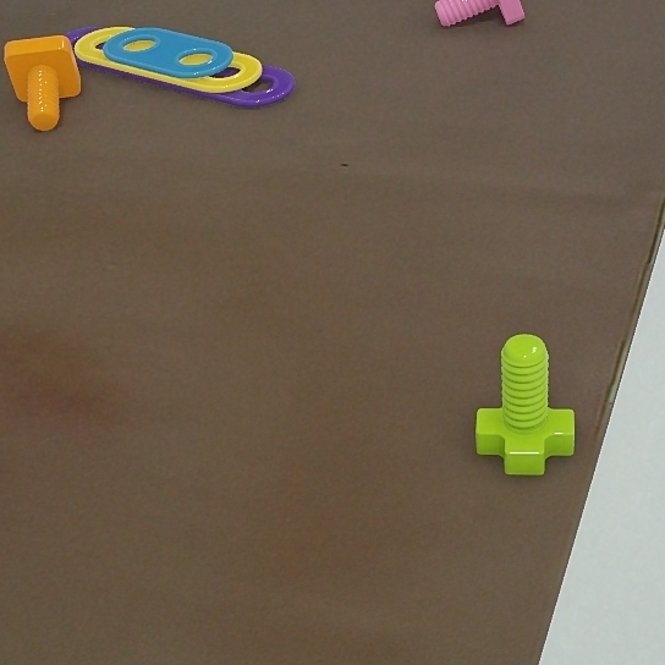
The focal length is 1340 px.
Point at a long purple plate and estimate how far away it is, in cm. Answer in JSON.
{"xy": [284, 87], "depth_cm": 89.8}
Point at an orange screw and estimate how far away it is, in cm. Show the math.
Position in the image: (29, 73)
Edges: (14, 90), (78, 71)
Apparent size = sqrt((78 - 14)^2 + (90 - 71)^2) = 67 px
Physical size: about 4.6 cm
Depth = focal length * physical size / apparent size = 1340 * 4.6 / 67 = 92.0 cm
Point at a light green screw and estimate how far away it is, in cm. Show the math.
Position in the image: (507, 428)
Edges: (525, 334), (525, 475)
Apparent size = 475 - 334 = 141 px
Physical size: about 6.3 cm
Depth = focal length * physical size / apparent size = 1340 * 6.3 / 141 = 59.9 cm
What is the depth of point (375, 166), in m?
0.815
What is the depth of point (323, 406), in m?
0.642
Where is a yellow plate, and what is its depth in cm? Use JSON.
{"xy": [89, 42], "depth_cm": 96.7}
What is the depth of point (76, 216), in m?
0.796
